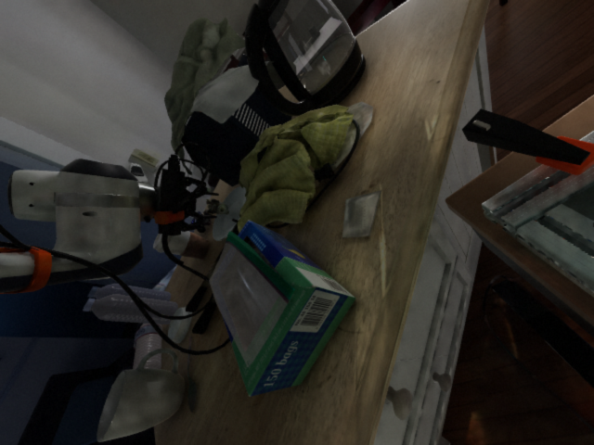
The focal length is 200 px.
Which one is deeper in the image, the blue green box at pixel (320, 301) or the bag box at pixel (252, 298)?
The bag box, it's more distant.
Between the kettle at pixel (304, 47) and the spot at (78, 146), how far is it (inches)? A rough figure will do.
roughly 45 in
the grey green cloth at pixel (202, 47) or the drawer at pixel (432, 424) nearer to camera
The grey green cloth is closer.
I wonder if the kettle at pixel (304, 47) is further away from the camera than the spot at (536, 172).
Yes.
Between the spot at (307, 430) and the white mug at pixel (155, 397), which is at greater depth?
The white mug at pixel (155, 397) is the farther one.
